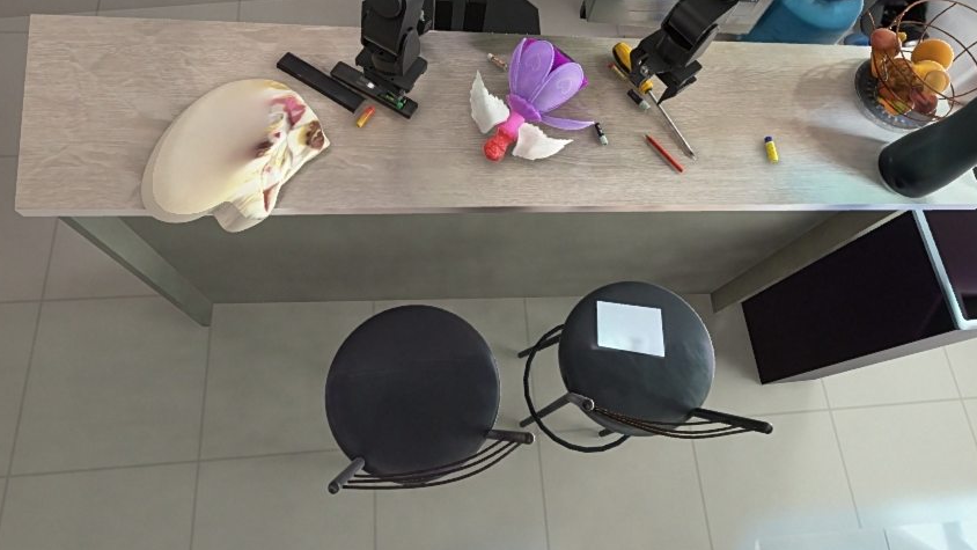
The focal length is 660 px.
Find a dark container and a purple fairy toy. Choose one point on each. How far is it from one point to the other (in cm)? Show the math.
Dark container: at (910, 158), depth ~ 118.4 cm
Purple fairy toy: at (548, 70), depth ~ 109.8 cm
Offset across the image ~ 67.3 cm
Depth offset = 118.4 - 109.8 = 8.6 cm
Total distance = sqrt(offset across the image**2 + depth offset**2) = sqrt(67.3**2 + 8.6**2) = 67.8 cm
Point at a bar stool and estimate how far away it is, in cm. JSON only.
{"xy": [616, 380], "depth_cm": 133.4}
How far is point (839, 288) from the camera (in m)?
1.719
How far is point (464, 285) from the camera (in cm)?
196.4
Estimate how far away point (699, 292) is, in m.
2.197
